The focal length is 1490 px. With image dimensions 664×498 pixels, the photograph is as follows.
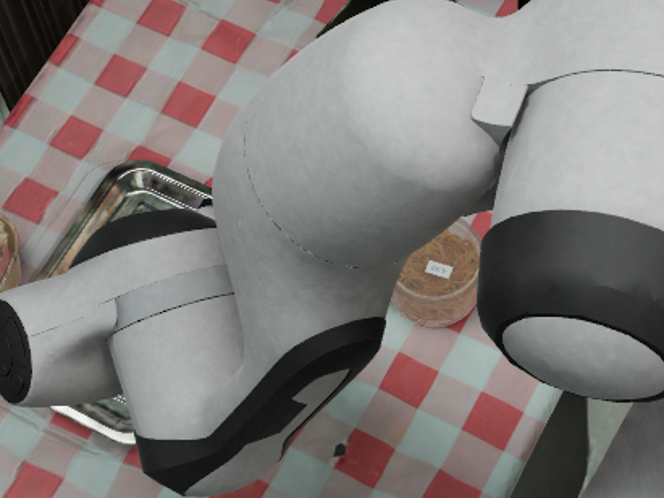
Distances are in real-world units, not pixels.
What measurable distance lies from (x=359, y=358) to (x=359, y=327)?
2.6 centimetres

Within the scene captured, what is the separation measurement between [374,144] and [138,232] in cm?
32.0

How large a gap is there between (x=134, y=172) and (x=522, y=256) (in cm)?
87.0

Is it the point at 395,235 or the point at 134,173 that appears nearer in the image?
the point at 395,235

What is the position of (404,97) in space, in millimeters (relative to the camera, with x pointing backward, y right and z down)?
(-621, 30, -63)

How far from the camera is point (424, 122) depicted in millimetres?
622

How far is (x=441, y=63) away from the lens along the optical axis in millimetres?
626

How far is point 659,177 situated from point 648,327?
58 mm

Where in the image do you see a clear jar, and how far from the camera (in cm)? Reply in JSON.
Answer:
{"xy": [458, 309], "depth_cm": 130.6}

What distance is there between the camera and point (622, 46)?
604mm

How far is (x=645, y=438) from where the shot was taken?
811 millimetres

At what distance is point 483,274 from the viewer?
0.600m

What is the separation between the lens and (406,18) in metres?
0.636

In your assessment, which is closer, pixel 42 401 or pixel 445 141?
pixel 445 141

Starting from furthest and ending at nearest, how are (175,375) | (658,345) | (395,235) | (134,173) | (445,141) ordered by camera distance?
(134,173) > (175,375) > (395,235) > (445,141) > (658,345)

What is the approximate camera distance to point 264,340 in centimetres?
76.6

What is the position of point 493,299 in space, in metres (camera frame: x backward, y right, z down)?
(-0.590, 0.063, 0.020)

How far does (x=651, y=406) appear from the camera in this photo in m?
0.804
